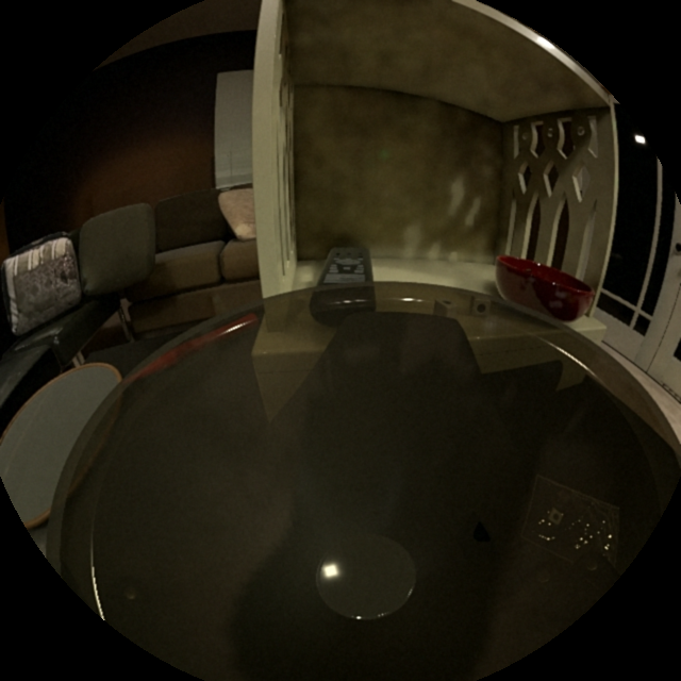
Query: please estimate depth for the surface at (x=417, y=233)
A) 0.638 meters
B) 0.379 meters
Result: B) 0.379 meters
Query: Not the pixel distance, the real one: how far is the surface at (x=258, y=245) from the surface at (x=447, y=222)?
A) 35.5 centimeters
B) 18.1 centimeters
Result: A) 35.5 centimeters
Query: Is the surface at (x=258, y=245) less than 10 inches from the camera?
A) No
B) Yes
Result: B) Yes
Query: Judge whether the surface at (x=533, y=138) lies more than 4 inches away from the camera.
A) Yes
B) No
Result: A) Yes
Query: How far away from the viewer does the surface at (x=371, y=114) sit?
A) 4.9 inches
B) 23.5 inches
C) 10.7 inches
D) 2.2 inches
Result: C) 10.7 inches
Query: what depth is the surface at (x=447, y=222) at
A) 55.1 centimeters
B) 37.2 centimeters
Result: B) 37.2 centimeters
